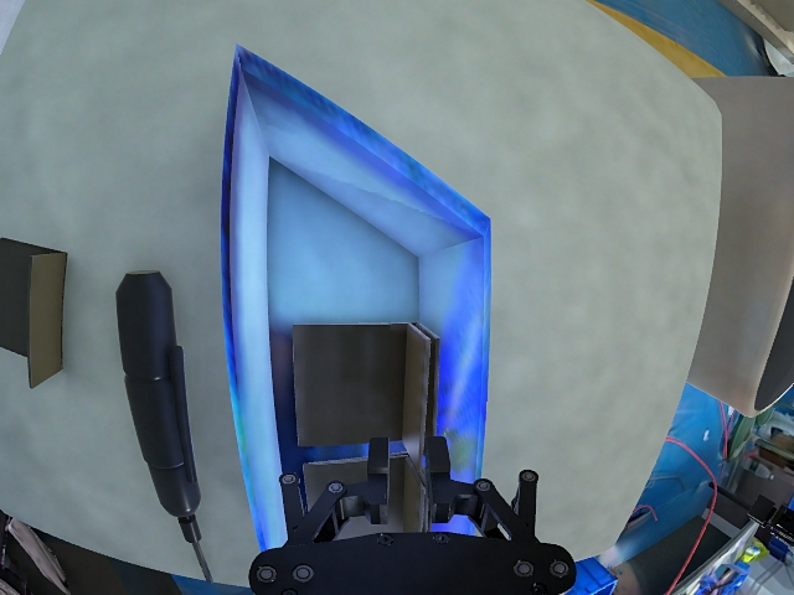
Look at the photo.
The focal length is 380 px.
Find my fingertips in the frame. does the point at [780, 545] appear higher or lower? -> lower
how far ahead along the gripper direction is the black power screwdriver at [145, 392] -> roughly 2.6 cm
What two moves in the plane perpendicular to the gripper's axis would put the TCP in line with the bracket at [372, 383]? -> left: 1.9 cm; down: 1.3 cm
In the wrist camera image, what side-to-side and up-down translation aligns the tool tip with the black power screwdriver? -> left: 14.0 cm; up: 0.6 cm
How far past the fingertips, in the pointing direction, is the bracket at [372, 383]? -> roughly 7.8 cm
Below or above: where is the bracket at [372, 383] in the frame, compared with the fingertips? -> above
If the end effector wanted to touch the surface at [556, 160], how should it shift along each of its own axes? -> right: 10.9 cm; up: 12.4 cm; forward: 14.1 cm
